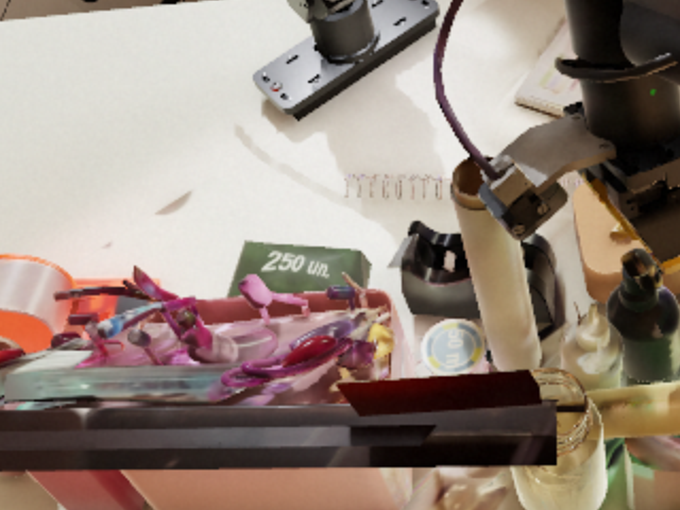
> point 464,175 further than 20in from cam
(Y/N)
Y
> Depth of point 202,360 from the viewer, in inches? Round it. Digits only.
33
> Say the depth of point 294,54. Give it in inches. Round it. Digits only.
45
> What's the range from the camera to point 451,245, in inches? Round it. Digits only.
37
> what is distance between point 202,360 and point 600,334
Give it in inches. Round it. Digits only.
11
